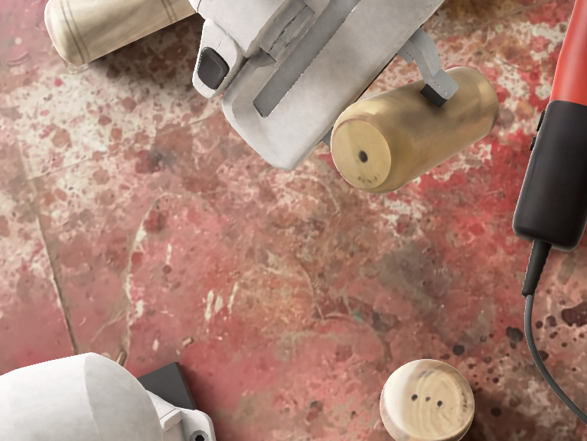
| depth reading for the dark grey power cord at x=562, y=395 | 98.5 centimeters |
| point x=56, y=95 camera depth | 111.5 centimeters |
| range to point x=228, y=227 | 107.5 centimeters |
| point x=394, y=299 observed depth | 104.6 centimeters |
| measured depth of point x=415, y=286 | 104.5 centimeters |
